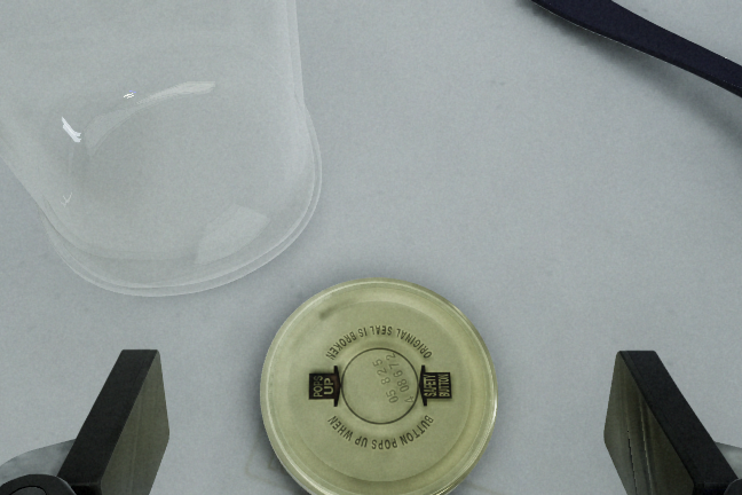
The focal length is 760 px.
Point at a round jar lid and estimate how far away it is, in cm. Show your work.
Pixel: (392, 423)
Edge pixels: (259, 386), (497, 386)
Apparent span = 497 - 259 = 238 px
Physical span ≈ 6.6 cm
Distance = focal length · physical span / apparent span = 760 · 6.6 / 238 = 21.1 cm
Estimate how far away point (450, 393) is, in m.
0.21
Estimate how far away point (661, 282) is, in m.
0.23
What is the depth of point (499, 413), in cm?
21.7
